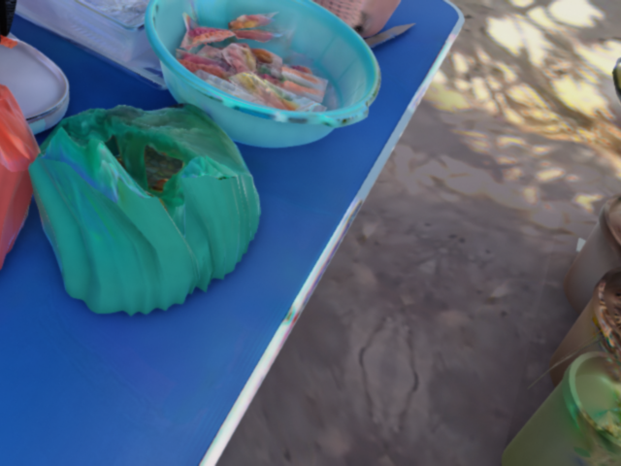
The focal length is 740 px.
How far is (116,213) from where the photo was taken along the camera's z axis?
0.67 m

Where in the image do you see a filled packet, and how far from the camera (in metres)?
[277,99], 0.947 metres

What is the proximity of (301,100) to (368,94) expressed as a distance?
0.285ft

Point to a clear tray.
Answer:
[151, 77]

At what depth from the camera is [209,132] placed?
33.92 inches

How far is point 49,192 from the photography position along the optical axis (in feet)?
2.25

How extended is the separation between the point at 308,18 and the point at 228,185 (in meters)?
0.42

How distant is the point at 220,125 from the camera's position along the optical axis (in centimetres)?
90.1

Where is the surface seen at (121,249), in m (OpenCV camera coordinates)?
(-0.175, 0.016, 0.689)

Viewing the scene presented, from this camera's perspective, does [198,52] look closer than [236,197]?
No

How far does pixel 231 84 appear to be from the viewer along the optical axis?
3.076 ft

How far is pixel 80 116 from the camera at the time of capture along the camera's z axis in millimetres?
825

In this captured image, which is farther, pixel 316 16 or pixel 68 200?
pixel 316 16

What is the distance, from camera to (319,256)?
87.0 centimetres

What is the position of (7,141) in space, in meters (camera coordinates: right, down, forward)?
(-0.286, -0.087, 0.698)

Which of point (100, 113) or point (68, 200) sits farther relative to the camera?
point (100, 113)

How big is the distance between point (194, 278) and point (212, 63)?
1.171 ft

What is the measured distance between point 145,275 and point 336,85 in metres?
0.47

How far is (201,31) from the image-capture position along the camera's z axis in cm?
101.2
